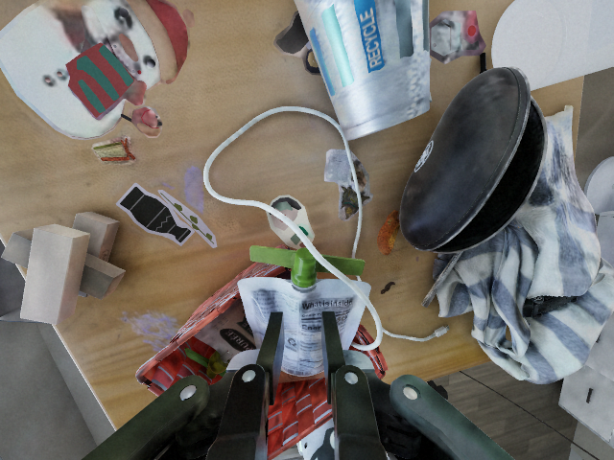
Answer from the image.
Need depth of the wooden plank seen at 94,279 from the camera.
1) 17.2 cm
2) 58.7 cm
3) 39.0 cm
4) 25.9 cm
1)
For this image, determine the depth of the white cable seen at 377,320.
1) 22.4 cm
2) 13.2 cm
2)
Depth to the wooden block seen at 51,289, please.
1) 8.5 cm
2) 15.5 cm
2)
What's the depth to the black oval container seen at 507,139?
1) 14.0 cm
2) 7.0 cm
1)
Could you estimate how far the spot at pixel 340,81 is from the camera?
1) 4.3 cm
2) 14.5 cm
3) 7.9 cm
2)
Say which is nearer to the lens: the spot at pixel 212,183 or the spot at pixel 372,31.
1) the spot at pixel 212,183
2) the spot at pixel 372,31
2)
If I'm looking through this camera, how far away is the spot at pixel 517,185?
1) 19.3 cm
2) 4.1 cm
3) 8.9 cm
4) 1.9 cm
1)
